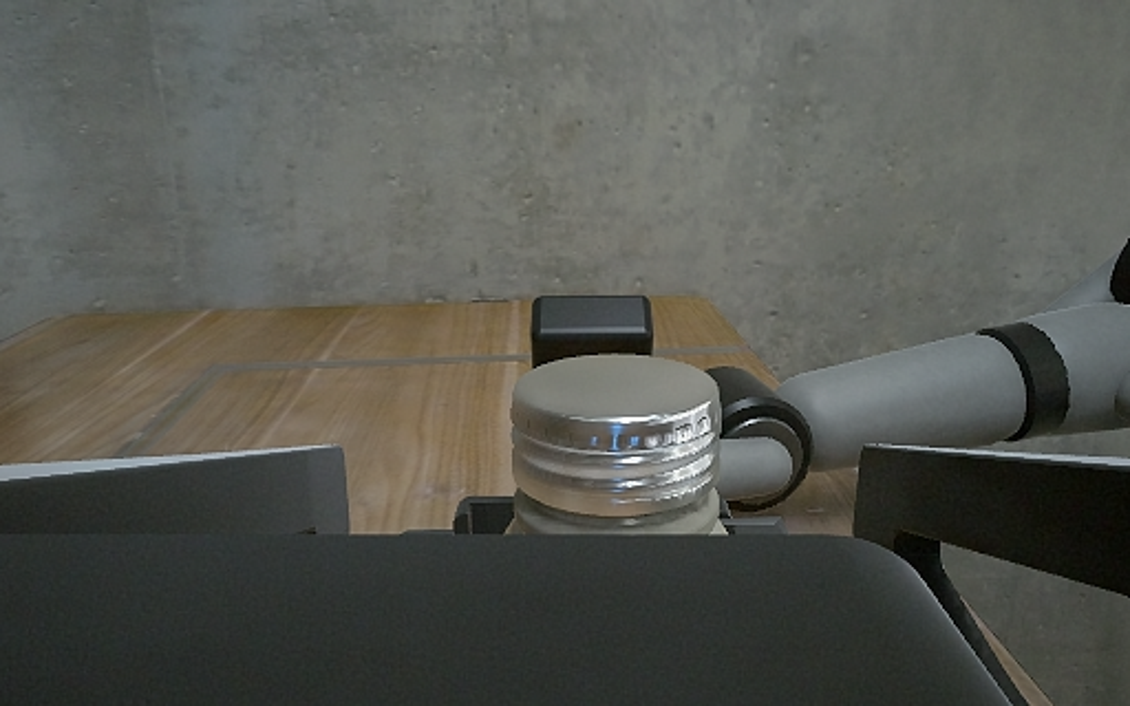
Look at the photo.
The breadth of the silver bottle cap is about 4 centimetres.
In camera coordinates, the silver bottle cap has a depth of 15 centimetres.
